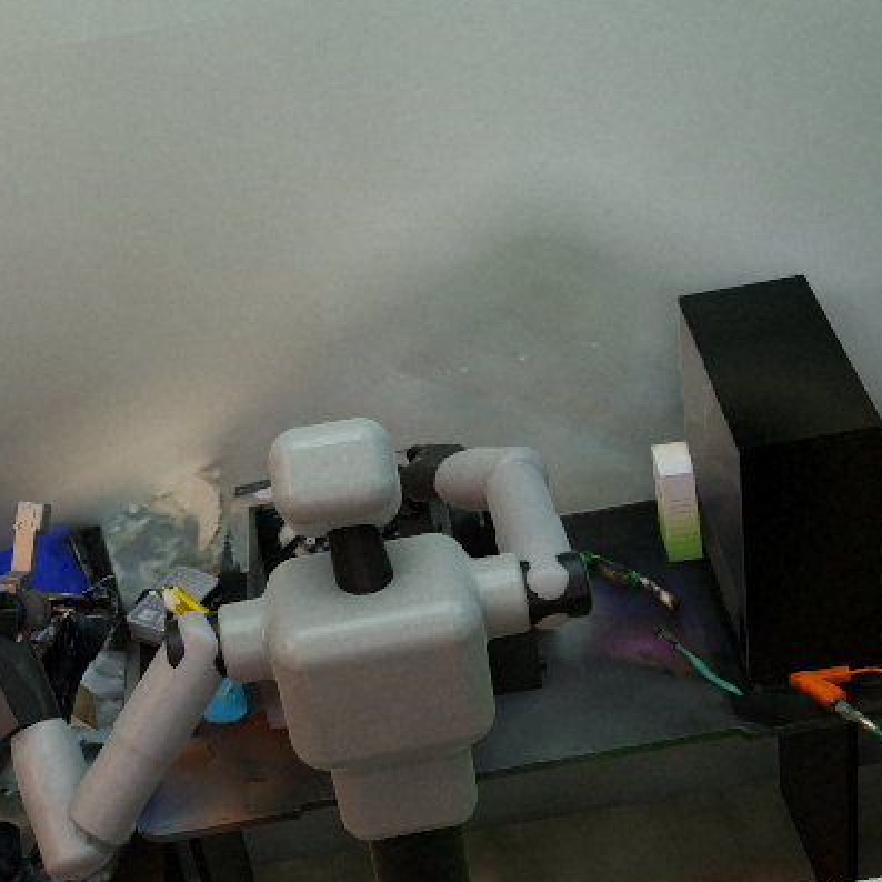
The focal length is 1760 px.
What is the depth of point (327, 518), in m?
2.074
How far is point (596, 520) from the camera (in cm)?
306.4
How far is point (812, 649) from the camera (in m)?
2.636
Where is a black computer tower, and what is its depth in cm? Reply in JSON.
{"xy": [807, 432], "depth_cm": 243.8}
